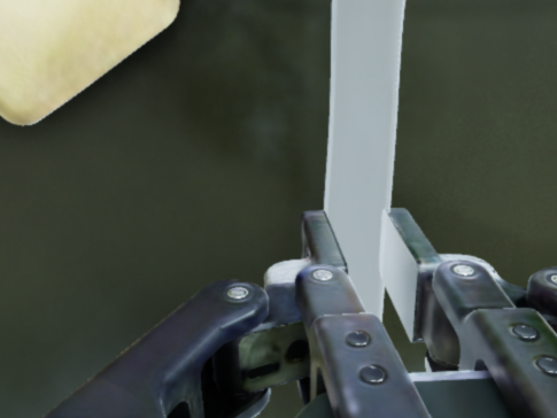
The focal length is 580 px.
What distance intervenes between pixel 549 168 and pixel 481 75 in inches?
1.62

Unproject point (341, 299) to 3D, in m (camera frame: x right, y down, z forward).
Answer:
(0.012, 0.018, 0.113)

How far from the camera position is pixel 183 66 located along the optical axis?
0.164 m

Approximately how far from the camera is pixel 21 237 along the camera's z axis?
0.185m

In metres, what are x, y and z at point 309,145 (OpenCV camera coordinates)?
(0.009, -0.020, 0.178)

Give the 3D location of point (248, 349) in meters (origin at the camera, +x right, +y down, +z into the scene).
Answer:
(-0.006, 0.028, 0.115)

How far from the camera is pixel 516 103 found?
177 mm

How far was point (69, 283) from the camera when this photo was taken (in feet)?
0.638

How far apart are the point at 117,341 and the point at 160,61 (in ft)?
0.340

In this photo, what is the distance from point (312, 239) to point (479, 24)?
0.261ft

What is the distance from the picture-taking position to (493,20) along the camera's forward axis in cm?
16.5

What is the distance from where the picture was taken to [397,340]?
21.7 cm

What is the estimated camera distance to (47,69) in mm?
144

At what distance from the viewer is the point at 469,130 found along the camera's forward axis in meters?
0.180

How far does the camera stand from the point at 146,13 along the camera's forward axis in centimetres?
14.2

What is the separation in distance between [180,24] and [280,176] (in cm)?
5.5
